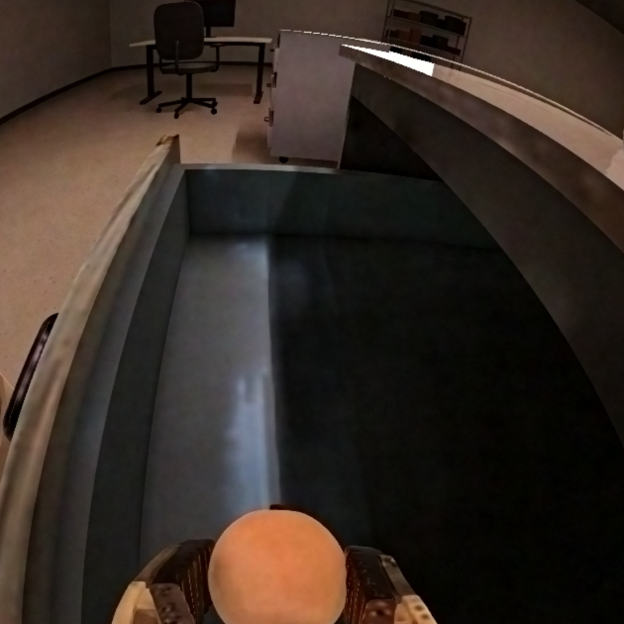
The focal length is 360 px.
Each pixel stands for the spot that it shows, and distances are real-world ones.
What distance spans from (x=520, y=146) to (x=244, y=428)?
0.22m

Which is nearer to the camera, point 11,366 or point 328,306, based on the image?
point 328,306

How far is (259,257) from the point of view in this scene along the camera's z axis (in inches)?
14.55

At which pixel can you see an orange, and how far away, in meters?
(298,594), 0.089 meters

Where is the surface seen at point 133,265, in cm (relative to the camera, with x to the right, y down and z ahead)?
(-11.9, -3.1, 21.8)

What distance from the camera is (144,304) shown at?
212 mm

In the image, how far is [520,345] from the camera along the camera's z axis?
33.0 cm

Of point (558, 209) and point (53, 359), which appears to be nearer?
point (558, 209)

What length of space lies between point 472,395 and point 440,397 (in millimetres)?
33

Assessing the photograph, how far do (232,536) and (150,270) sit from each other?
7.02 inches

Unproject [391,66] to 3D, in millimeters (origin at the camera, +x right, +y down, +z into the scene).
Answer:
(54, -156, 190)

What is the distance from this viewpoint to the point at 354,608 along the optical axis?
90 mm

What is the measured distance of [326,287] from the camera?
0.35 metres

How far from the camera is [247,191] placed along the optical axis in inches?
14.23

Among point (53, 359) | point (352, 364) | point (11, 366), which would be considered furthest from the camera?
point (11, 366)

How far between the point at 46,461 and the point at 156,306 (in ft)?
0.50

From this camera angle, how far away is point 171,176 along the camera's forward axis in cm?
31.7

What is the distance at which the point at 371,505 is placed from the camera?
0.677ft
